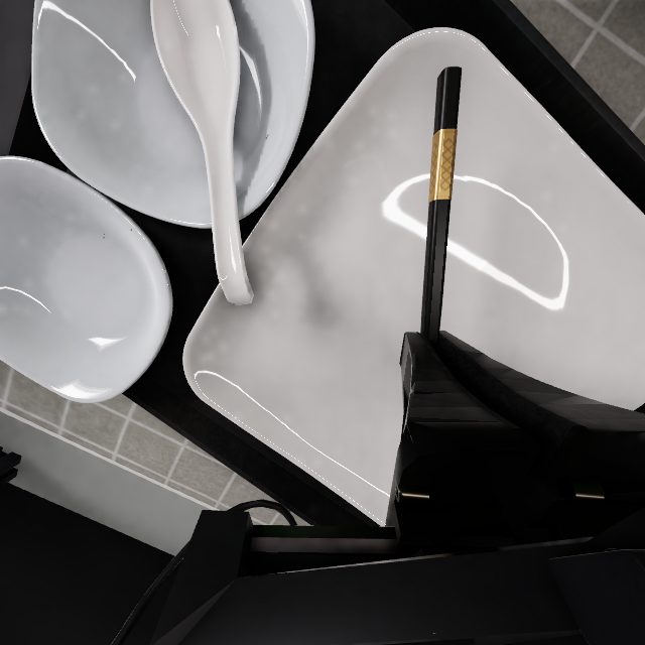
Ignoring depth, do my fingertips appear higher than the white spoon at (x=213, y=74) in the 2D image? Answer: No.
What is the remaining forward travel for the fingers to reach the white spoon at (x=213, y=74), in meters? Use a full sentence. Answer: The forward offset of the white spoon at (x=213, y=74) from the gripper's fingertips along the gripper's pointing direction is 0.075 meters.
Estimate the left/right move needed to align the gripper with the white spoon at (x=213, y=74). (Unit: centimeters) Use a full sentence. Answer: Measured sideways from the fingers, the position of the white spoon at (x=213, y=74) is 10.6 centimeters to the left.
